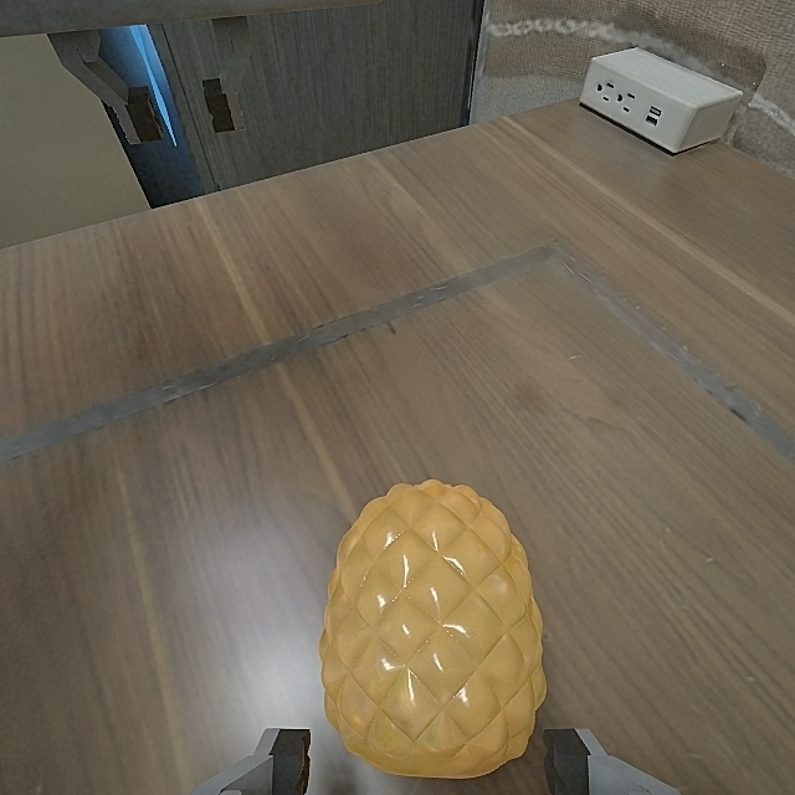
> What would it take, sideways and vertically, for the arm to point at the spot at pixel (482,398) in millimetres?
To center the spot at pixel (482,398) on the tool axis, the gripper moves 45mm right and 135mm up.
> Please tell me the depth of the spot at pixel (512,425) as seen from the camera. In millimetres, please.
The range from the camera to the spot at pixel (512,425) is 293mm.
> How far is the spot at pixel (488,526) from the end effector fingertips in millimetres?
The straight-line distance between the gripper tips and the spot at pixel (488,526) is 77mm.
